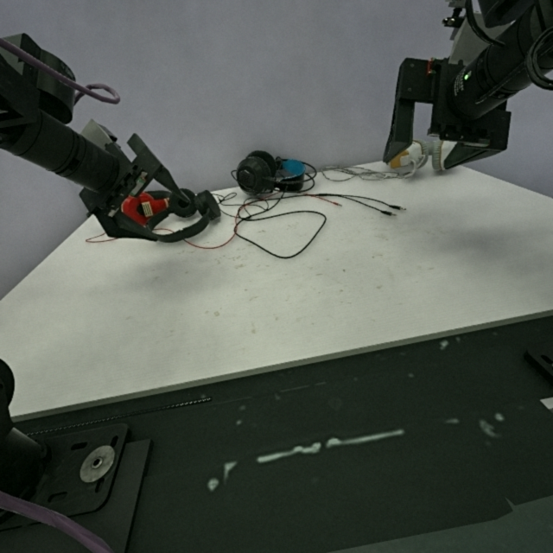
Q: how much farther is the spot at pixel [157, 19] compared to the spot at pixel [9, 438]
A: It's 15.7 inches deeper.
Q: I need to know which is nearer the camera, the spot at pixel [101, 516] or the black headphones at pixel [207, 207].
A: Closer: the spot at pixel [101, 516]
Q: Let me know whether the spot at pixel [522, 27] is farther from the camera than 20 inches. Answer yes or no.
A: no
Q: Work out whether the spot at pixel [184, 290] or the spot at pixel [291, 498] is the more distant one.
A: The spot at pixel [184, 290] is farther.
Q: Tell me how far into the scene the spot at pixel [79, 19] sits, measured from the camera.
A: I'd say 24.1 inches.
Q: What is the distance between the black headphones at pixel [207, 207] and the spot at pixel [291, 498], measured point to point?
A: Somewhere around 22.4 inches.
Q: Tell me the distance between the spot at pixel [184, 290] and the spot at pixel [101, 516].
A: Somewhere around 11.7 inches.
